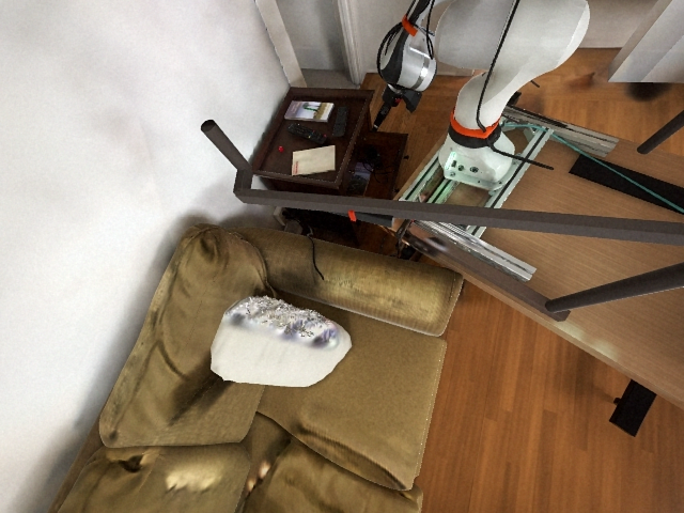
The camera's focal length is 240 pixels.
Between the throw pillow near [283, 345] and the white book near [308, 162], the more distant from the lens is the white book.
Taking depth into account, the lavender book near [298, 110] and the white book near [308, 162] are 0.313 m apart.
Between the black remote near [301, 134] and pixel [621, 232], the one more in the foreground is pixel [621, 232].
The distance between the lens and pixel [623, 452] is 1.016 m.
